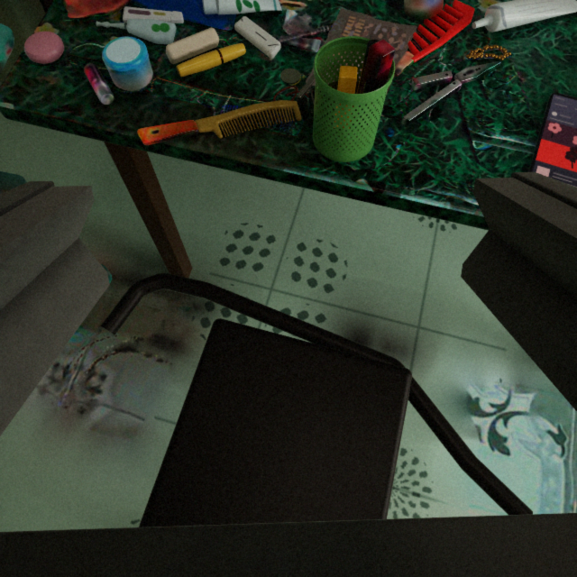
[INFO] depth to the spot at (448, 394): 1208 millimeters
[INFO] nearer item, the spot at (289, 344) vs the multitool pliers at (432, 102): The multitool pliers at (432, 102)
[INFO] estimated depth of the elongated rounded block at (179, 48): 626 millimeters
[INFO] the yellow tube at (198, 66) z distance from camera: 624 millimeters
